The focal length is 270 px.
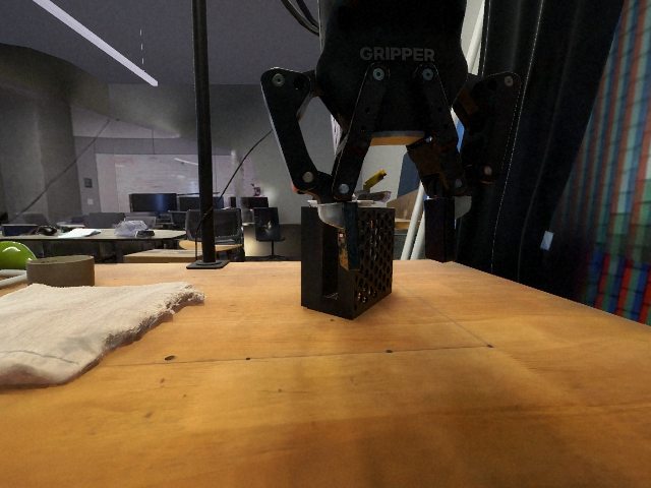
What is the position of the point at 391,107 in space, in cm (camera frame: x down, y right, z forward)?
(-7.1, 3.4, 13.9)

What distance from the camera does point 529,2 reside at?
2.088 ft

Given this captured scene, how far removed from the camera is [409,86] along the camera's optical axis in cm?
13.9

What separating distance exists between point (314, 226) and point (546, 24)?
2.232 ft

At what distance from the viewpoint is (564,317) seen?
335mm

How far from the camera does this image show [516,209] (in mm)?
650

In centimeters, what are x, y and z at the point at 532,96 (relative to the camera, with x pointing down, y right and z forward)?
(-32.5, 45.4, 58.9)

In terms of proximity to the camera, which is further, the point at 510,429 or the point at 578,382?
the point at 578,382

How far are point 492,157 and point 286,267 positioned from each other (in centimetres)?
50.9

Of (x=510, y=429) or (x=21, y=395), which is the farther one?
(x=21, y=395)

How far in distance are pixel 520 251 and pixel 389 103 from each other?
67.9cm

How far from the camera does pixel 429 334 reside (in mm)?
285

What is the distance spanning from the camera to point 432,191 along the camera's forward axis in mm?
161

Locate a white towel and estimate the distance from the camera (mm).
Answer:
(69, 332), 229 mm

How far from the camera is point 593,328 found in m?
0.303

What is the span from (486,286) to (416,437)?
1.295 feet

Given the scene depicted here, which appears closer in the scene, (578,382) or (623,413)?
(623,413)

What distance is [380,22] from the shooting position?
5.15 inches
